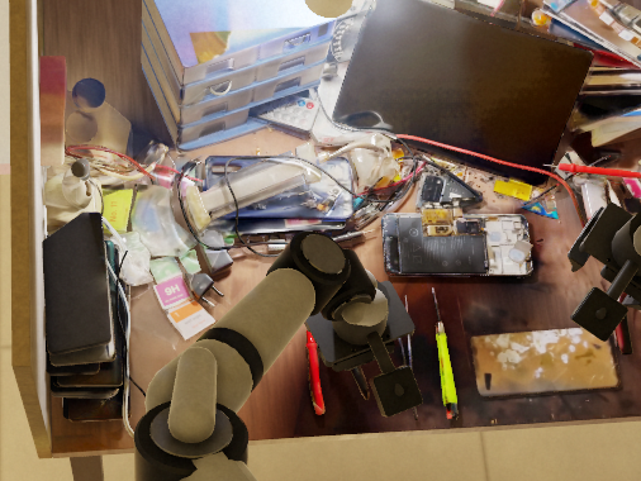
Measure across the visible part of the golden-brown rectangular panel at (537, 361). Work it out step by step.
True size: about 16.9 cm
Opposite edges: (473, 366), (616, 355)
Size in pixels = sqrt((616 - 473)^2 + (366 - 355)^2) = 143 px
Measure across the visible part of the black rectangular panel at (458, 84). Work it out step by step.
True size: about 27.0 cm
Opposite edges: (353, 50), (568, 121)
Size in pixels = sqrt((568 - 353)^2 + (121 - 50)^2) = 226 px
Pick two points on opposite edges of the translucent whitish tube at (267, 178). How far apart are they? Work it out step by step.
True size: about 9.4 cm
Opposite edges: (233, 190), (310, 164)
Size in pixels = sqrt((310 - 233)^2 + (190 - 164)^2) = 81 px
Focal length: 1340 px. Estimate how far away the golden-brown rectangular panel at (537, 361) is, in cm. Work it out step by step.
Distance from the camera = focal length * true size / size in pixels = 1340 * 16.9 / 143 = 158.4 cm
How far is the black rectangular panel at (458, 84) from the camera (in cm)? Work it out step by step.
Distance from the camera = focal length * true size / size in pixels = 1340 * 27.0 / 226 = 160.1 cm
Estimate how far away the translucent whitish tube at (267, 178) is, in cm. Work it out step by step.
Distance from the camera = focal length * true size / size in pixels = 1340 * 9.4 / 81 = 155.5 cm
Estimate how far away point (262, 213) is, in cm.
158.0
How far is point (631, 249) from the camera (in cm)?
135.7
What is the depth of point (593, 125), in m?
1.617
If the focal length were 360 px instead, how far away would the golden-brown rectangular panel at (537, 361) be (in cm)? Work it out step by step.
Distance from the camera = focal length * true size / size in pixels = 360 * 16.9 / 143 = 42.5 cm
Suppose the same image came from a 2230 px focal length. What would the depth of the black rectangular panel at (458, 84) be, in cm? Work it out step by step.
Distance from the camera = focal length * true size / size in pixels = 2230 * 27.0 / 226 = 266.4 cm
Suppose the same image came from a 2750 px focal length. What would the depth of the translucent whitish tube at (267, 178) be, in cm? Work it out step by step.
Distance from the camera = focal length * true size / size in pixels = 2750 * 9.4 / 81 = 319.1 cm
